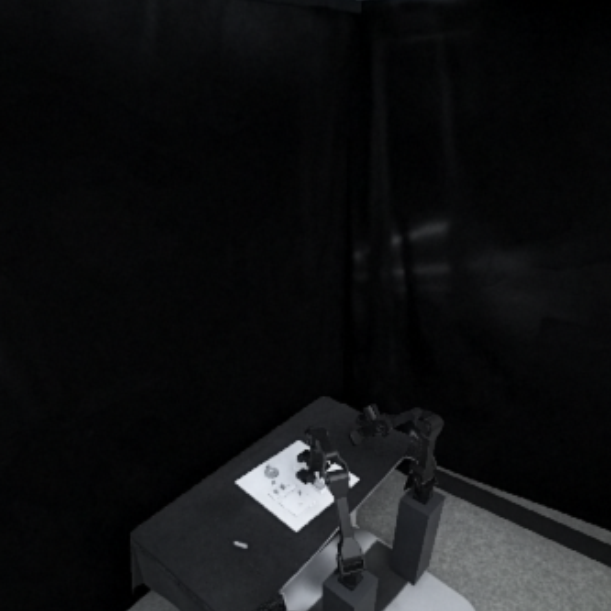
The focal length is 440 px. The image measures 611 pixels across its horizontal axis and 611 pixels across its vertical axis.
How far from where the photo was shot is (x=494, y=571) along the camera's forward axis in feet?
6.606

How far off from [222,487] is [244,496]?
11.4 centimetres

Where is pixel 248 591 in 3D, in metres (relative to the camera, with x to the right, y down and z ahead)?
(-0.198, 1.049, 1.257)

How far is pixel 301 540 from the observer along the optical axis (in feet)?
4.746

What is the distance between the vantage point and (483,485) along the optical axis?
263.1 centimetres

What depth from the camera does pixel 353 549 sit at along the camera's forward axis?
49.10 inches

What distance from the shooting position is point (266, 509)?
159.9 cm

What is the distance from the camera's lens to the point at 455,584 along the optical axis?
1.952 meters

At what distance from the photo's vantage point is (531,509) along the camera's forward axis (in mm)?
2421

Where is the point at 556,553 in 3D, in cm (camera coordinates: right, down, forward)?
(146.3, 157.3, 210.6)

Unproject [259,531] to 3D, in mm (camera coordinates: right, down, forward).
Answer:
(-180, 968, 1494)

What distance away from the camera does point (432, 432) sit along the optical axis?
1.482 meters

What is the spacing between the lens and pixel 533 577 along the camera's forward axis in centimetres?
197.0
